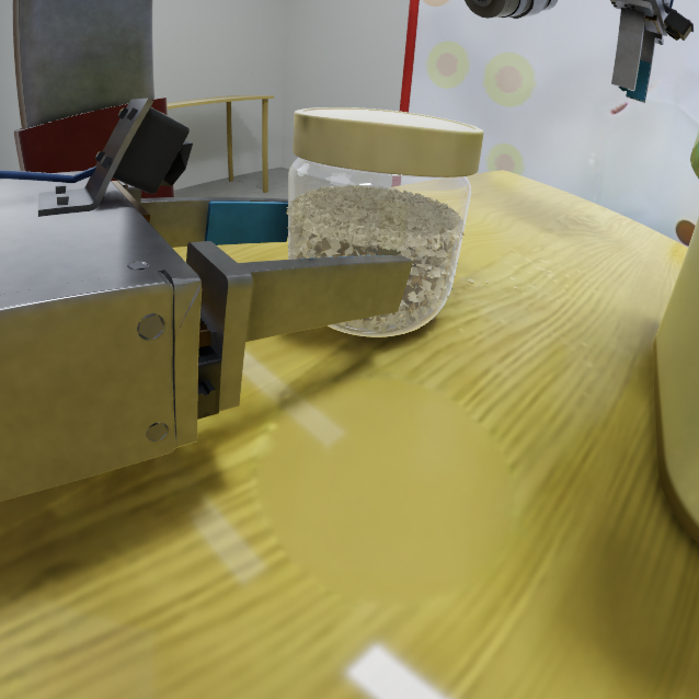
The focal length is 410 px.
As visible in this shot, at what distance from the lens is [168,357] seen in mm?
76

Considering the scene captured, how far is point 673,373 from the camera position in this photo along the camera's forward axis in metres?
0.15

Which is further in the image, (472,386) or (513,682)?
(472,386)

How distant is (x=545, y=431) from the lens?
15.4 centimetres

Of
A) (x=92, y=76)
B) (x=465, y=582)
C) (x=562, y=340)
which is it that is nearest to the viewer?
(x=465, y=582)

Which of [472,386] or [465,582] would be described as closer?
[465,582]

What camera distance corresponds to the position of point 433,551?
0.11 meters

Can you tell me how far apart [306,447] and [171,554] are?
0.198 ft

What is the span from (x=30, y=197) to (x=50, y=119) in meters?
0.23

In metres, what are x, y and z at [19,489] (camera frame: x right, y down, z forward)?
(-0.070, 0.029, 0.063)

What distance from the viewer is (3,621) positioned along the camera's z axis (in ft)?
0.24

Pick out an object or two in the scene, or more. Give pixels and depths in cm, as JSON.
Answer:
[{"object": "beige jar lid", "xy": [362, 130], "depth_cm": 13.0}]

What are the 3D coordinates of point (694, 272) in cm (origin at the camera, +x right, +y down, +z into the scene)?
(17.7, -4.1, 15.5)

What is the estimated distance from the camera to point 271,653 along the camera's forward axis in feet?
0.28

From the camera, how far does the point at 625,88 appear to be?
0.26 m

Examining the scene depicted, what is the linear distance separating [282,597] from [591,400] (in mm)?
159

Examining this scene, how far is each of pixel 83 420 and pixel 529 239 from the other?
1.193 ft

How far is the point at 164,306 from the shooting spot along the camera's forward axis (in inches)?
2.74
